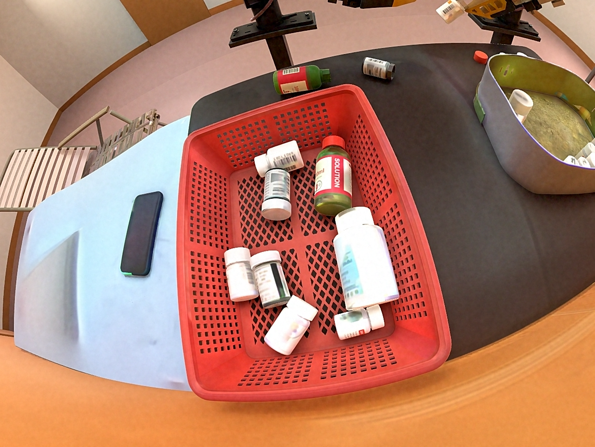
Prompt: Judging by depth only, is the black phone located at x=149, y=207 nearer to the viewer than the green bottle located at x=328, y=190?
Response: No.

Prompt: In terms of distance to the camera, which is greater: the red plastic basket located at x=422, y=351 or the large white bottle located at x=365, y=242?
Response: The large white bottle.

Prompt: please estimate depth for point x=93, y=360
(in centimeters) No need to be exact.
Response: Approximately 32 cm.

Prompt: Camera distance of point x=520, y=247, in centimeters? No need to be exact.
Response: Approximately 23 cm.

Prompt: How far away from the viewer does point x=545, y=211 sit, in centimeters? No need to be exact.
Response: Approximately 23 cm.

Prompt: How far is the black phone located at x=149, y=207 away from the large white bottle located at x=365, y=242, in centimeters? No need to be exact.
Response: Approximately 36 cm.

